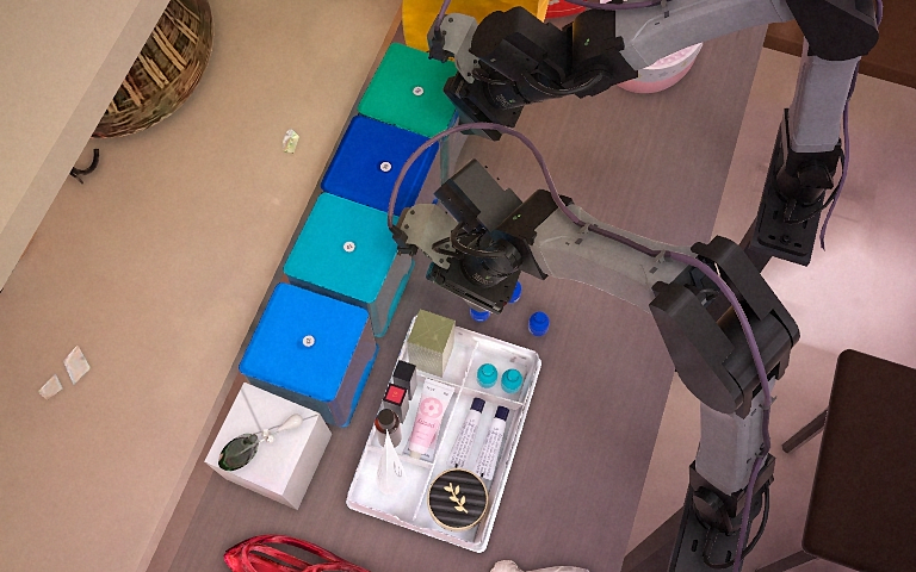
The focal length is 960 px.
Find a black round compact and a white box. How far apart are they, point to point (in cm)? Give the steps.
Black round compact: pixel (453, 510), depth ≈ 112.7 cm
White box: pixel (291, 461), depth ≈ 108.4 cm
Offset in the image plane ≈ 19.4 cm
Depth offset = 112.7 - 108.4 = 4.3 cm
Distance = √(offset in the image plane² + depth offset²) = √(19.4² + 4.3²) = 19.9 cm
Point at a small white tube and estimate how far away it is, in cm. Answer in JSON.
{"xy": [464, 447], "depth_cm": 117.6}
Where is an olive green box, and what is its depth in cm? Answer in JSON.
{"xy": [427, 343], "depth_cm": 113.8}
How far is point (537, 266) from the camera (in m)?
0.959
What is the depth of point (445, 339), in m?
1.141
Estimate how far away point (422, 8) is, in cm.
127.2
